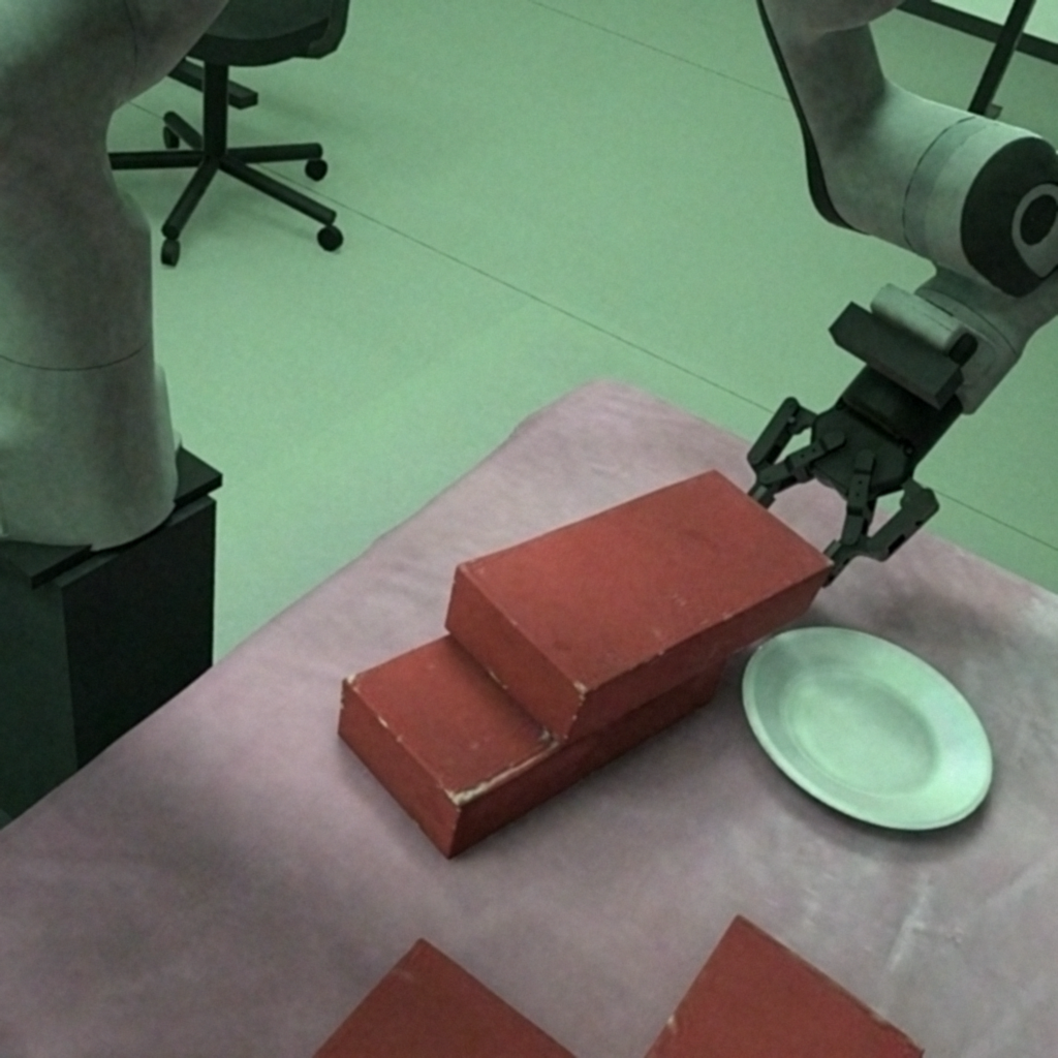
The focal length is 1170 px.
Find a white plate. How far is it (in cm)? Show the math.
Position in the image: (826, 711)
Edge pixels: (747, 667), (988, 788)
Size in the image = sqrt((988 - 747)^2 + (788 - 667)^2) = 270 px
Real size: about 17.7 cm
Distance = focal length * real size / size in the image = 1170 * 17.7 / 270 = 76.7 cm
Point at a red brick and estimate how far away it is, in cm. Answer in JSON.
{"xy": [527, 622], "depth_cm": 69.4}
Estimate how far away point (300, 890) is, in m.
0.656
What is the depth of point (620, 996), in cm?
64.3
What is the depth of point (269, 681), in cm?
76.7
